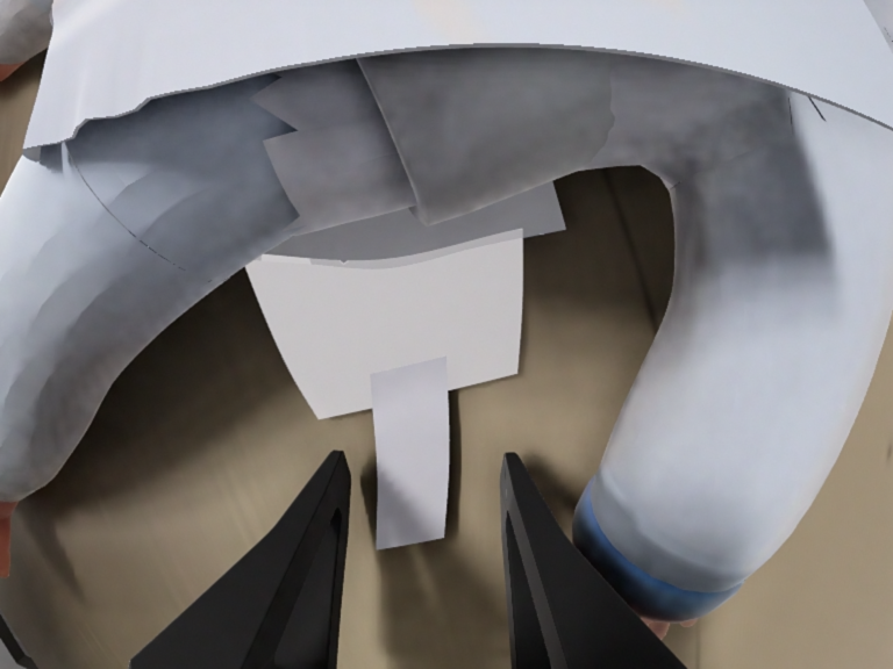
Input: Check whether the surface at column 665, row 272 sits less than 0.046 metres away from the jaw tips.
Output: no
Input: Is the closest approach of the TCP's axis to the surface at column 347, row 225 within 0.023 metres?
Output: no
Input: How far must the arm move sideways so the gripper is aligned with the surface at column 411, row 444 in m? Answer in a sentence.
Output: It comes to 0.004 metres to the left.
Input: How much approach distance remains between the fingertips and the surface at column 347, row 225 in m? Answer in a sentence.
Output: That'd be 0.045 metres.
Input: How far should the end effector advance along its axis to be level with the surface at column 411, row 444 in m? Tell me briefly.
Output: 0.007 metres from the fingertips.
